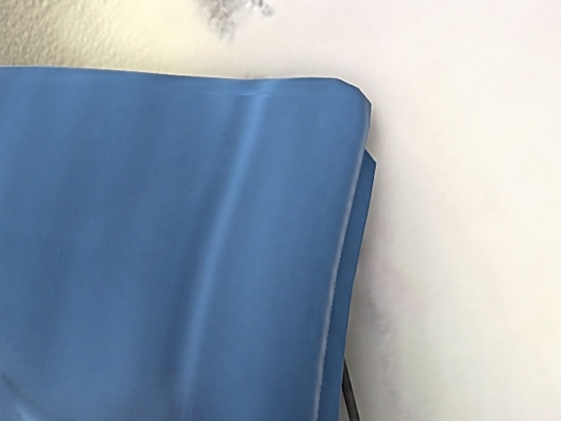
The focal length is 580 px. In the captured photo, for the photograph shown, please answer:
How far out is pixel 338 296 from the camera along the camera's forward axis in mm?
127

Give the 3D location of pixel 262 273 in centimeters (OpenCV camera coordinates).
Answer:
(-0.4, 1.3, 11.7)

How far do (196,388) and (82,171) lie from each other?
0.198 ft

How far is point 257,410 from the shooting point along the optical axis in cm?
10.8

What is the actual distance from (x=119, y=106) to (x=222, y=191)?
3.8 centimetres

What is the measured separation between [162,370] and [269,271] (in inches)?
1.21

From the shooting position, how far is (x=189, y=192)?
5.31 inches

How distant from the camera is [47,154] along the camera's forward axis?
0.142 m

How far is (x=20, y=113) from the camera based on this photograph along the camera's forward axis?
0.484 feet

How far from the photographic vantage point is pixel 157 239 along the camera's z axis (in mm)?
131

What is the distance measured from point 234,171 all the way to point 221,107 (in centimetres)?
1.9

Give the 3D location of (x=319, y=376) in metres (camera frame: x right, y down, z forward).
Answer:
(0.008, 0.033, 0.114)

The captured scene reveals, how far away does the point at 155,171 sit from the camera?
0.139 metres

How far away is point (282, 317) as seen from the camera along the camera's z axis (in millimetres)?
113

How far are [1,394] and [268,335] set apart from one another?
2.49 inches

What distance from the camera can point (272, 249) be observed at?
11.9 cm

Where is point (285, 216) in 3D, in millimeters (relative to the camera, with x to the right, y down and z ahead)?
(1, 1, 122)

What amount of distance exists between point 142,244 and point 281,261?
35mm
